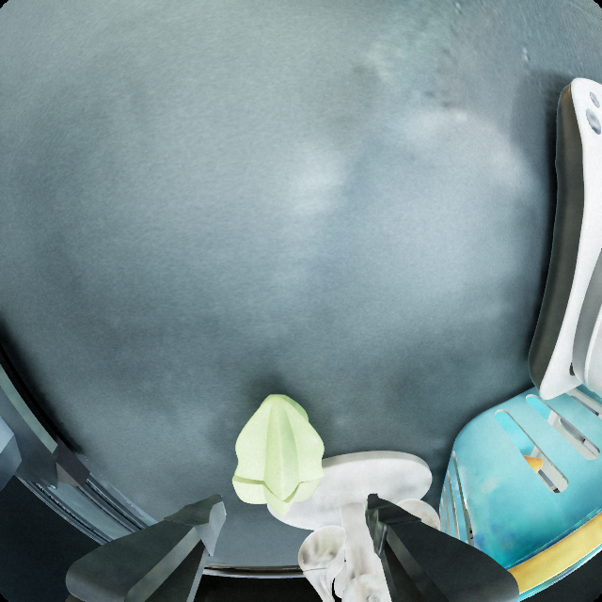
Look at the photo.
gripper nearer pixel column 344, row 187 vs pixel column 373, row 390	Pixel column 373, row 390.
required lateral move for the ladle	Right.
TCP to the ladle along tool axis	18 mm.
tool-frame up/down offset to the ladle	68 mm down.
end effector line-up move for pixel column 554, row 285	130 mm to the right, then 99 mm up.
